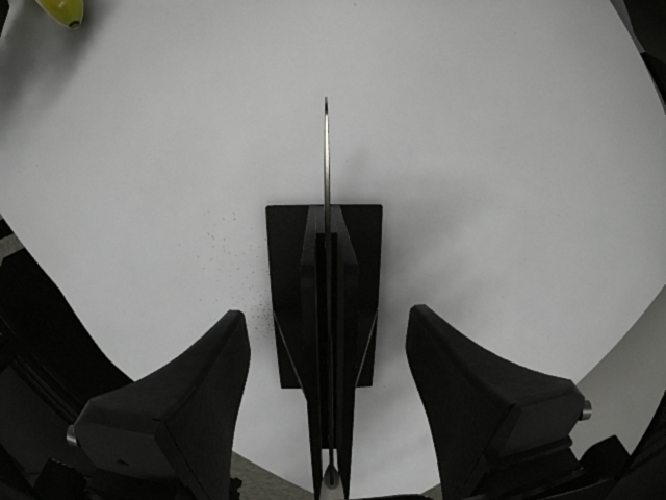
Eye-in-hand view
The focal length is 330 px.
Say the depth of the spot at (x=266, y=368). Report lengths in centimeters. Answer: About 26.7 cm.
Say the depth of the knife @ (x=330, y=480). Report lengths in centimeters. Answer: About 13.1 cm.
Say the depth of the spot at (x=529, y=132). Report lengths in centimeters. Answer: About 21.3 cm.
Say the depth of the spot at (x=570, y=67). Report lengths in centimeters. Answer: About 19.5 cm.
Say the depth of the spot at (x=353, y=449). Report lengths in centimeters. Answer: About 30.7 cm.
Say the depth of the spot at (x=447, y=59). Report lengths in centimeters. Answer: About 19.6 cm.
